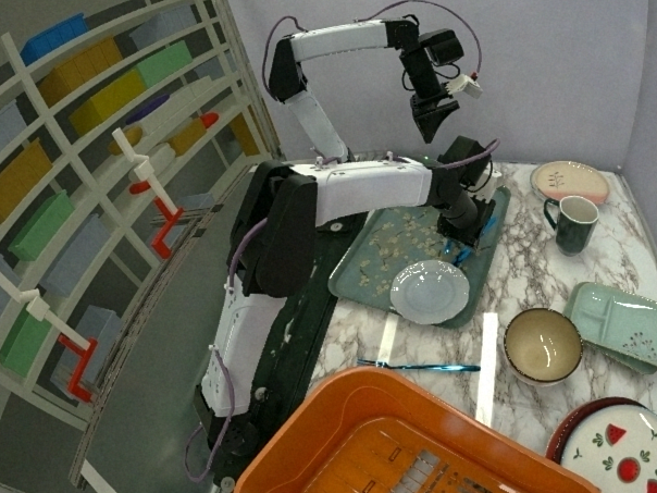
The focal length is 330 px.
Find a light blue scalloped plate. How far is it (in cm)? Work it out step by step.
Location: (439, 283)
Edge pixels: (390, 292), (468, 292)
Apparent size = 468 − 390 = 78 px
Real size ≈ 14.7 cm
Depth = focal length × real size / apparent size = 330 × 14.7 / 78 = 62.2 cm
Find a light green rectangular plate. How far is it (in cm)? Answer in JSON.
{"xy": [654, 329], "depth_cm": 44.3}
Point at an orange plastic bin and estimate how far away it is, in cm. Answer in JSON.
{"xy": [335, 423], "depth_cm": 43.8}
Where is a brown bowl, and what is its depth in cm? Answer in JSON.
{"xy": [535, 334], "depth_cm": 51.8}
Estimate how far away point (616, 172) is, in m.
0.793
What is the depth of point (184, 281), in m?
0.840
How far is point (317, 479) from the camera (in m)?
0.440
